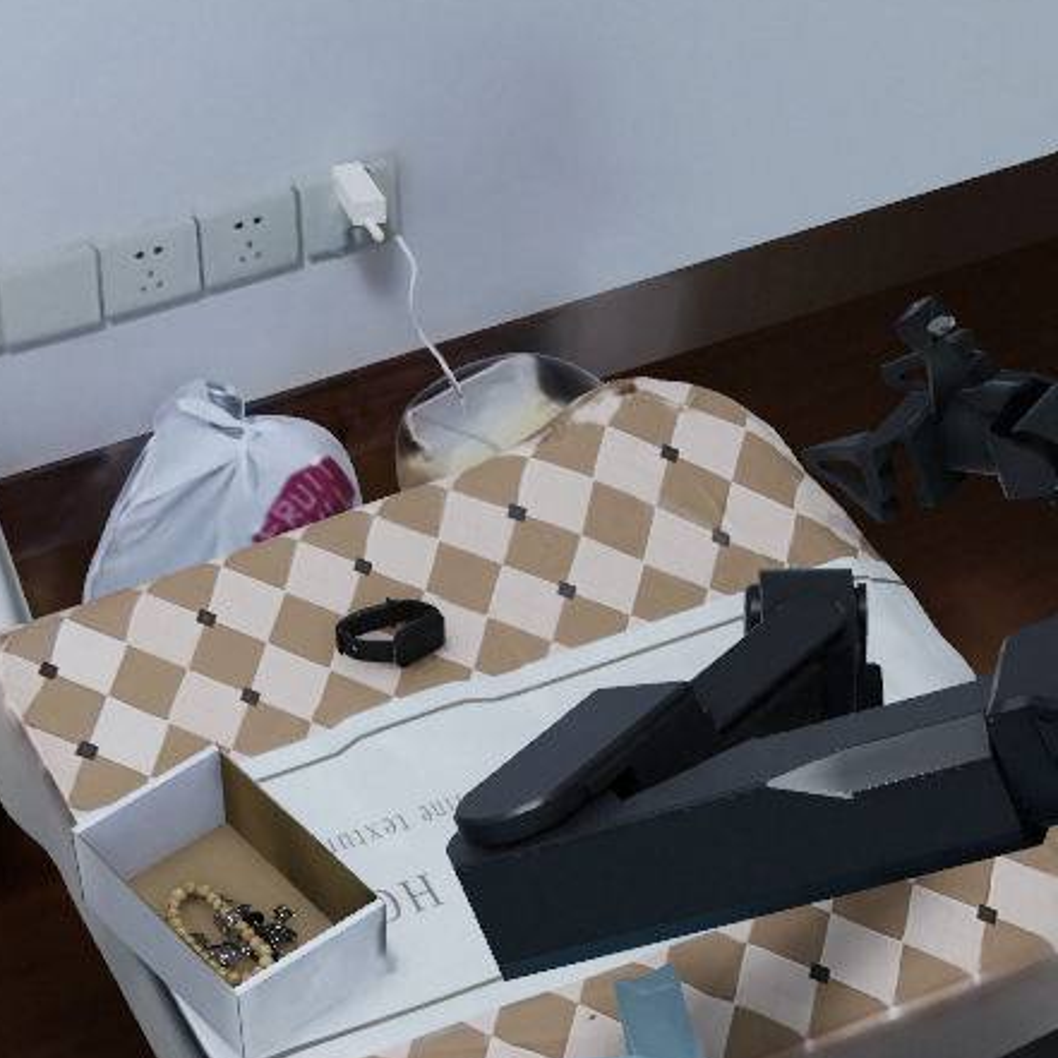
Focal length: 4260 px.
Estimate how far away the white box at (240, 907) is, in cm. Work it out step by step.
Physical span ≈ 19.9 cm
Endpoints: (127, 794), (338, 1005)
Apparent span = √((338 - 127)² + (1005 - 794)²) = 298 px
Depth = focal length · physical span / apparent span = 4260 · 19.9 / 298 = 284.5 cm
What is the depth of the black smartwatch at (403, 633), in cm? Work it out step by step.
Physical span ≈ 7.7 cm
Endpoints: (336, 626), (445, 638)
Apparent span = √((445 - 336)² + (638 - 626)²) = 110 px
Depth = focal length · physical span / apparent span = 4260 · 7.7 / 110 = 298.2 cm
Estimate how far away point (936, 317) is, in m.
2.89
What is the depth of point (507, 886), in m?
2.42
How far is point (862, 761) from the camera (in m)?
2.33
